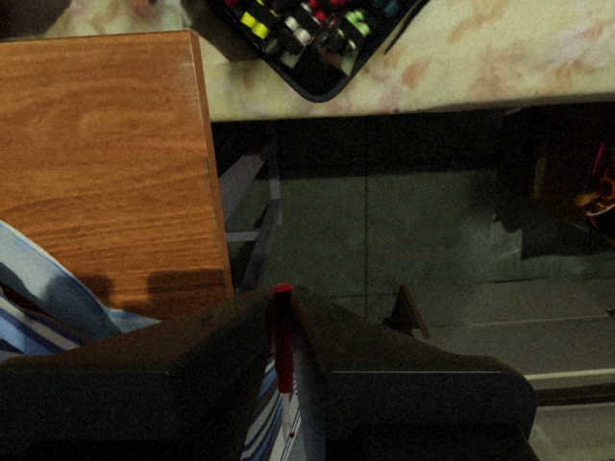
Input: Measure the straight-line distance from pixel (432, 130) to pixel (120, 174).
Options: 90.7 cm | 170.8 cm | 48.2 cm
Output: 90.7 cm
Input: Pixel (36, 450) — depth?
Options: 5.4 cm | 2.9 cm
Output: 5.4 cm
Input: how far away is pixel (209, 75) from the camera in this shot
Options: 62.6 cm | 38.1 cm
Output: 38.1 cm
